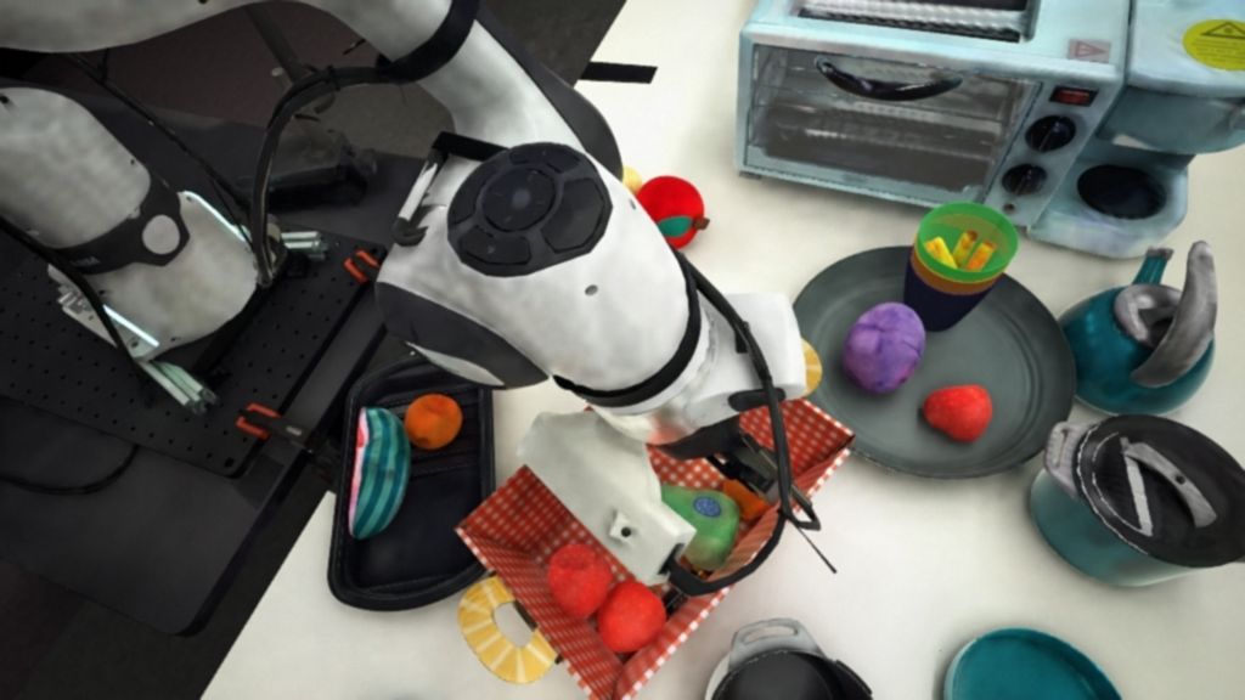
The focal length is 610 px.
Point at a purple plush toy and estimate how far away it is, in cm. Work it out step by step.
Pixel: (878, 342)
Endpoints: (851, 381), (917, 314)
Size in the image = sqrt((917 - 851)**2 + (381 - 314)**2) = 94 px
Real size ~ 8.4 cm
Distance = focal length * real size / size in the image = 610 * 8.4 / 94 = 54.5 cm
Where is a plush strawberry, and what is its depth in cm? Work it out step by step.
Pixel: (585, 581)
Endpoints: (562, 609), (593, 547)
Size in the image = sqrt((593 - 562)**2 + (609 - 547)**2) = 69 px
Real size ~ 5.2 cm
Distance = focal length * real size / size in the image = 610 * 5.2 / 69 = 46.0 cm
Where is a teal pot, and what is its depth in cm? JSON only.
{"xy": [1091, 542], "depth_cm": 44.9}
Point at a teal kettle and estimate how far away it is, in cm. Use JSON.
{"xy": [1113, 380], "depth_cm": 52.3}
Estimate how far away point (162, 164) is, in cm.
87.1
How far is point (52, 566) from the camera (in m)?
0.577
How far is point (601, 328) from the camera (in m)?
0.261
